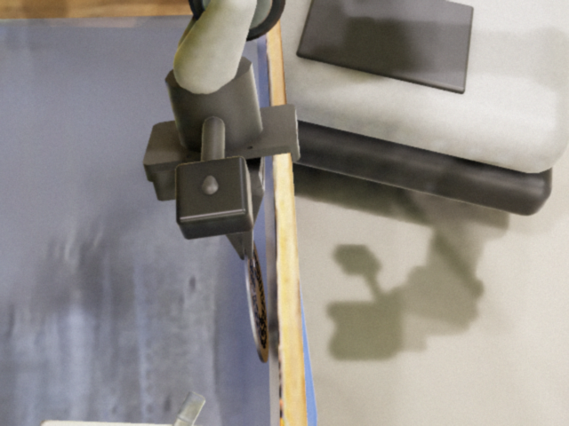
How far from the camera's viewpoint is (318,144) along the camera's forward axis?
97.2 centimetres

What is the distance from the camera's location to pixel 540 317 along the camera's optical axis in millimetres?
984

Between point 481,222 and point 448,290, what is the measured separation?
12.1 centimetres

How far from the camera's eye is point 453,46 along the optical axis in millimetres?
944

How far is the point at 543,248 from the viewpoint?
104.2 centimetres

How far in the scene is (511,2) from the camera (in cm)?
101.1

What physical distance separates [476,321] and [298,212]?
0.864 ft

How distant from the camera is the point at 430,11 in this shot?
3.194 ft

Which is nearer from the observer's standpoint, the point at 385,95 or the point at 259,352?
the point at 259,352

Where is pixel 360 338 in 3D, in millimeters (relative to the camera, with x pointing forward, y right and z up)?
(942, 90, -150)

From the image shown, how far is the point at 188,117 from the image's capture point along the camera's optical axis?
0.504m

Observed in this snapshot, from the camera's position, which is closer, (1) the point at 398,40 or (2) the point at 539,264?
(1) the point at 398,40

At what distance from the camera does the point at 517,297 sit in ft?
3.268

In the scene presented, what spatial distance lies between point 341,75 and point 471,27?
186mm

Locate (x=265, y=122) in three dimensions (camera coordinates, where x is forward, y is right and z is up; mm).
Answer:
(541, -13, 62)

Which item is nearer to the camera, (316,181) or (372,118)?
(372,118)

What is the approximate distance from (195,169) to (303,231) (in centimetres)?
56.4
